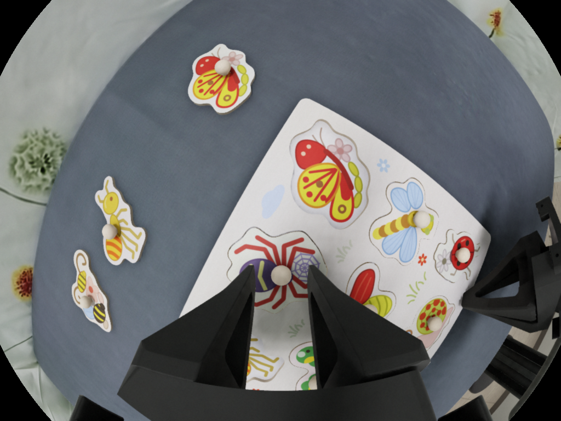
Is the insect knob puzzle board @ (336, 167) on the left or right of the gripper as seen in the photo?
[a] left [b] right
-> b
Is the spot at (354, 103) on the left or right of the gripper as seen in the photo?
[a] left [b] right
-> b
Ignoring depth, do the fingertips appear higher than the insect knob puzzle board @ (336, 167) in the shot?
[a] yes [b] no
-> b
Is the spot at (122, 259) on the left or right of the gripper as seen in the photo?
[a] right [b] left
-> b
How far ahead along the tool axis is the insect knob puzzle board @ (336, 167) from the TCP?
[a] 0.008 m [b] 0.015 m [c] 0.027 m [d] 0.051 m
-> d
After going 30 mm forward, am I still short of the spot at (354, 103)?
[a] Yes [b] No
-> a
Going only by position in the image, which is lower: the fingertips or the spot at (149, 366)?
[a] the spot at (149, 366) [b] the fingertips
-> a
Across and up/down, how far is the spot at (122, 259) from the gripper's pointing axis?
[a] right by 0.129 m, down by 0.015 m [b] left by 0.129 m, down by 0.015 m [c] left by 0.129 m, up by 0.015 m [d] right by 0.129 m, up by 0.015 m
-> b
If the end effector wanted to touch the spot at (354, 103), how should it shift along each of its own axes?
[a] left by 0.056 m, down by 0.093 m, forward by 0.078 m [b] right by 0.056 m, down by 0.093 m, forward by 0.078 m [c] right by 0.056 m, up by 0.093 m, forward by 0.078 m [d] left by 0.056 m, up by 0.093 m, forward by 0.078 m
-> c
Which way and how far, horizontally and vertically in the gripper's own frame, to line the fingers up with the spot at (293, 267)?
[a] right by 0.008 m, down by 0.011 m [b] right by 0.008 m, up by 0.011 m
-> a
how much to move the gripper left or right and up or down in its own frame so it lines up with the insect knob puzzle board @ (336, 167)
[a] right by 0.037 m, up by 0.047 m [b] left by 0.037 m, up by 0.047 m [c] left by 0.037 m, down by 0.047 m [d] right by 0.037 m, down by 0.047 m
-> a
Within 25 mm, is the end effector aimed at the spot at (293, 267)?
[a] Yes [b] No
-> a
